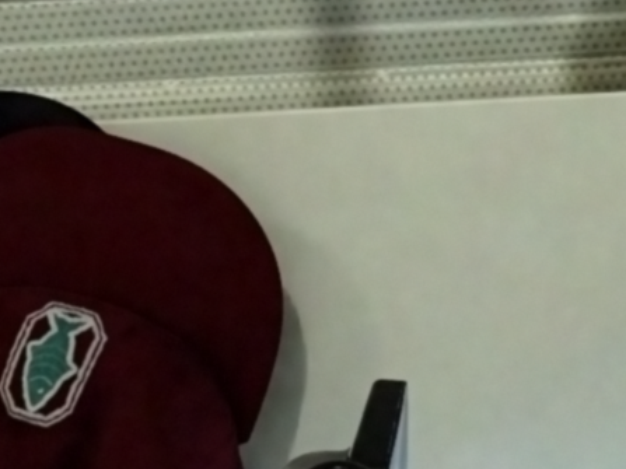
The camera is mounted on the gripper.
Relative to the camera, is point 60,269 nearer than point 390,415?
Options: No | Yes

No

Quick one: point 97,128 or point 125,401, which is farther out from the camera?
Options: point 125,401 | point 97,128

point 97,128

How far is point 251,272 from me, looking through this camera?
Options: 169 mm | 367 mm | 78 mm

367 mm

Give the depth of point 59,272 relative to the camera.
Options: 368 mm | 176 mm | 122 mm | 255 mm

368 mm

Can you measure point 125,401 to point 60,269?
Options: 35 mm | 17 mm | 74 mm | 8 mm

74 mm

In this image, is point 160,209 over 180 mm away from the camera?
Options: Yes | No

Yes

